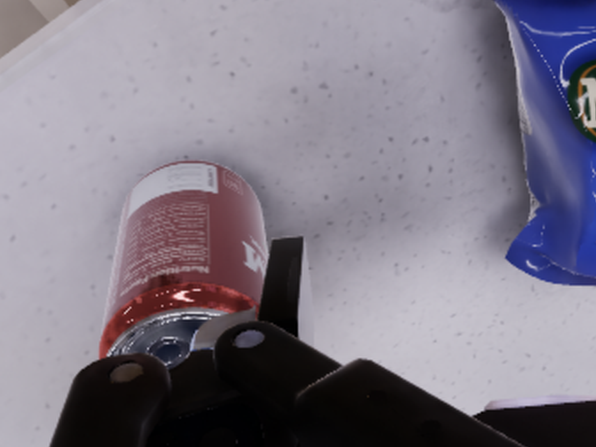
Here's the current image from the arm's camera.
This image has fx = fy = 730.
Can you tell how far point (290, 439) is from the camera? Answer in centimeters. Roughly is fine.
12
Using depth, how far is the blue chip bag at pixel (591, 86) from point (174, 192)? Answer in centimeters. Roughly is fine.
16
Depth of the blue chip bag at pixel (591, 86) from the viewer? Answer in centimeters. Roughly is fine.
26
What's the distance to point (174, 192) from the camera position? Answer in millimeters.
276
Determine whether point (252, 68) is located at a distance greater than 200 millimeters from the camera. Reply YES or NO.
YES
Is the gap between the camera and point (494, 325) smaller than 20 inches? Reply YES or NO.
YES
